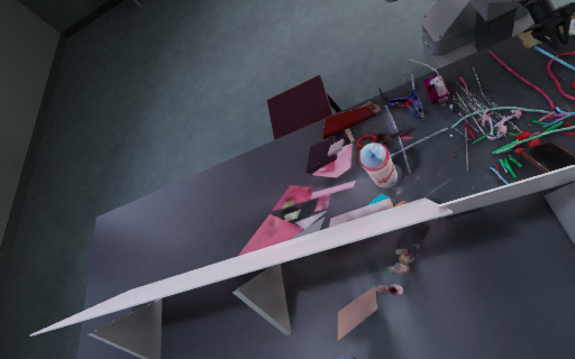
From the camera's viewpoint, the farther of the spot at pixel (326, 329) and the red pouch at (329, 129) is the red pouch at (329, 129).
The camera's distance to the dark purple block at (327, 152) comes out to 125cm.
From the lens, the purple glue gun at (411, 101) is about 119cm away.
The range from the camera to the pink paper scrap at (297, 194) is 126cm.
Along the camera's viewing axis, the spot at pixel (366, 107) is 127cm out.
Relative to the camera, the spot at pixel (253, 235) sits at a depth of 128cm.
